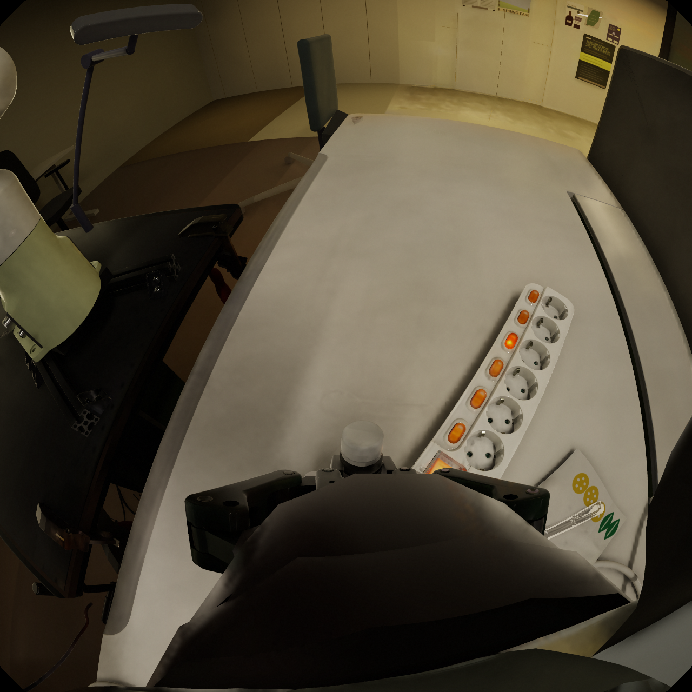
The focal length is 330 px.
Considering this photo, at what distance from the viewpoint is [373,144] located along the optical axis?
0.696m

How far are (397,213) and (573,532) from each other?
1.714ft

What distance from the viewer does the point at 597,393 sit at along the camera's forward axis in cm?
31.5

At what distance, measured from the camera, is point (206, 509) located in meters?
0.090

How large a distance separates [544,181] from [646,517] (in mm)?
688

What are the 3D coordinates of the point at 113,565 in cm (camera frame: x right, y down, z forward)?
(-32.5, 30.7, 29.8)

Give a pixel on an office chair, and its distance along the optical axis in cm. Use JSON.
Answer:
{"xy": [317, 55], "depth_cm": 114.1}

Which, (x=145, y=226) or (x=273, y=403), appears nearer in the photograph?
(x=273, y=403)

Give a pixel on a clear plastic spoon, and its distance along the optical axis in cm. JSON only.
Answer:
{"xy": [575, 518], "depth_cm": 23.5}

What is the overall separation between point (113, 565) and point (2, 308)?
702mm

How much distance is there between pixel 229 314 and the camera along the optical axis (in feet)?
1.400

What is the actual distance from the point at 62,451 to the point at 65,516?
88mm

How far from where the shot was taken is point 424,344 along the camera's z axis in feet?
1.230

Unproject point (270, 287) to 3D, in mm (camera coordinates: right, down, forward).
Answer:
(-106, -83, 446)

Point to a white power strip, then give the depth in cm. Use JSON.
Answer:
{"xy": [505, 367], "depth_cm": 30.9}

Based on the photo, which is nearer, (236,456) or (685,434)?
(685,434)

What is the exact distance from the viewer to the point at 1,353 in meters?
0.402

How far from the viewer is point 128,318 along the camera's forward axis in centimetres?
40.4

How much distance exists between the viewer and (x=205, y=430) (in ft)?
1.102

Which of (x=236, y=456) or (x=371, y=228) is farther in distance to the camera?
(x=371, y=228)
